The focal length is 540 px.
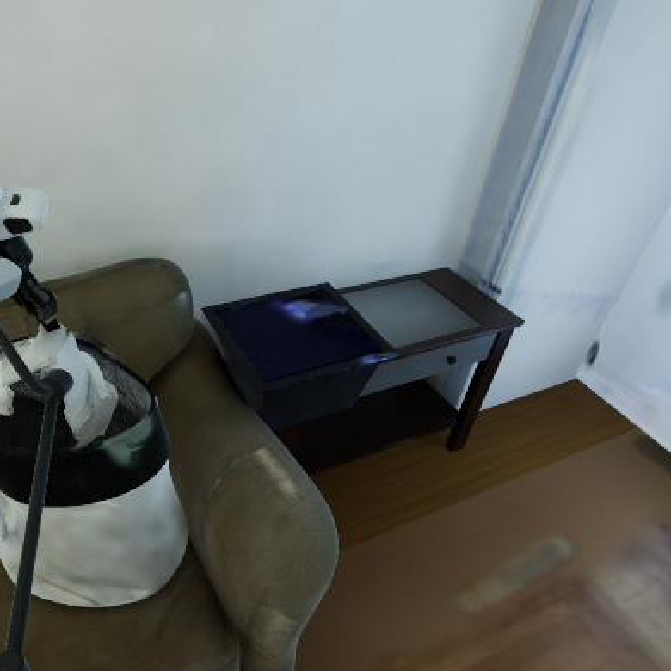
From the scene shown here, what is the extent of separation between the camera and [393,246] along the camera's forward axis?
2.010 meters

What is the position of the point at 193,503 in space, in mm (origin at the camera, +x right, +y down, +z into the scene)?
(-301, 357, 1060)

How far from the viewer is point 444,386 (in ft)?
7.719

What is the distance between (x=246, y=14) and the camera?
4.514 feet

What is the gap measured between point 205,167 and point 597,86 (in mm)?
1124

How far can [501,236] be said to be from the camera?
1996mm

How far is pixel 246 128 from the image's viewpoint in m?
1.502

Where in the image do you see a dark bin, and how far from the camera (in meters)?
(317,398), 1.292 meters

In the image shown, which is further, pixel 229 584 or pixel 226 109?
pixel 226 109

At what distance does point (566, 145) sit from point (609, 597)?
4.648 ft

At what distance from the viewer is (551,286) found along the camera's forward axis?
7.227ft

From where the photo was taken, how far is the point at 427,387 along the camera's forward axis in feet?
7.491

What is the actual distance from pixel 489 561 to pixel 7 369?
1595 mm

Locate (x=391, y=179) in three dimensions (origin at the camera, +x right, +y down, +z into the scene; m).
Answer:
(0.159, -0.461, 1.854)

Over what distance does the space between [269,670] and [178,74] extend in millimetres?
1359

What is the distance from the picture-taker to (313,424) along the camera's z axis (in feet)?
6.554

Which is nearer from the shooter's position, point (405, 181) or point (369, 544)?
point (369, 544)
